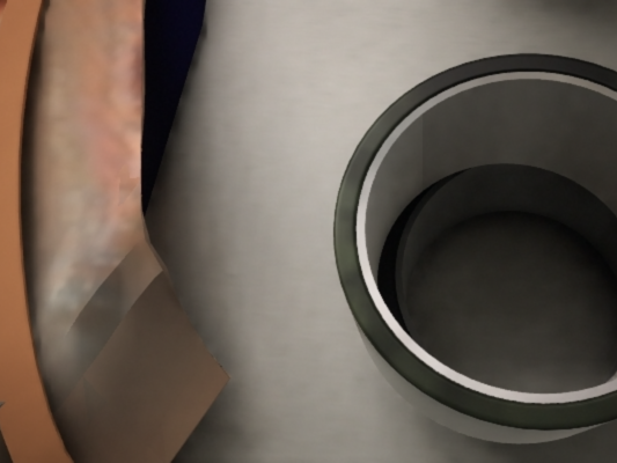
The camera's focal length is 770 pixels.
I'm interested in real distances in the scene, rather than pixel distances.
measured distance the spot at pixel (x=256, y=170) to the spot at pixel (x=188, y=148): 3.0 centimeters
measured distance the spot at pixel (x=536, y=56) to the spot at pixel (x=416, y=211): 6.3 centimeters
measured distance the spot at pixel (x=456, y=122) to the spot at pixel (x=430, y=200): 3.9 centimeters
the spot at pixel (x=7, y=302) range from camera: 21.5 centimeters
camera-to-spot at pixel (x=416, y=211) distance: 23.3 centimeters
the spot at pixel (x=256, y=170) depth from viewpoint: 30.0 centimeters
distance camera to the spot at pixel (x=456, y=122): 20.2 centimeters
